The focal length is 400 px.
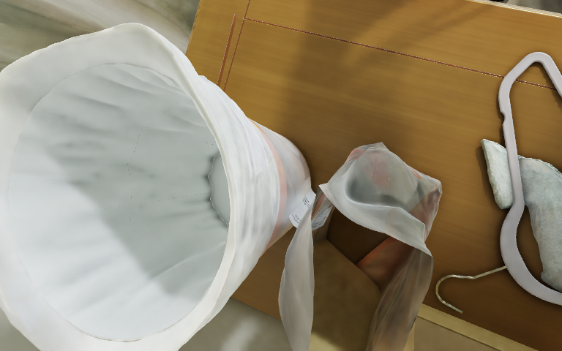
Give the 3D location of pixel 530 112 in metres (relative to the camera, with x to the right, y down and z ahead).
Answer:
(0.300, -0.076, 0.478)

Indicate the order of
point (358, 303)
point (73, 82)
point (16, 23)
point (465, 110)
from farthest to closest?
point (16, 23) > point (465, 110) > point (358, 303) > point (73, 82)

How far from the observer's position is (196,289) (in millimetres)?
364

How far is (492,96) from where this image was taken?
0.49m

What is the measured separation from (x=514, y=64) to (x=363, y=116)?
18.9 centimetres

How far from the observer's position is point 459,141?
50.4 cm

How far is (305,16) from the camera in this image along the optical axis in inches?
22.11

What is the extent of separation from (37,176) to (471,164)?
47.7 cm

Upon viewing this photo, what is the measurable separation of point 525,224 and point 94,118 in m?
0.49

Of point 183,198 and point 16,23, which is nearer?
point 183,198

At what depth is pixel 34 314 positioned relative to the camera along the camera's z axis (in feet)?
1.02

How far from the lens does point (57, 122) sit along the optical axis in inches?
13.50

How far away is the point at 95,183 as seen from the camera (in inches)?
16.01

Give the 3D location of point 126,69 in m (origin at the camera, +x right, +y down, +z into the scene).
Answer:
(-0.117, -0.081, 0.303)

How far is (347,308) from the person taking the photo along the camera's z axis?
16.73 inches

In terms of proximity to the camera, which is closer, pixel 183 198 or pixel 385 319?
pixel 385 319

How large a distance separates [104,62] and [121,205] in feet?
0.60
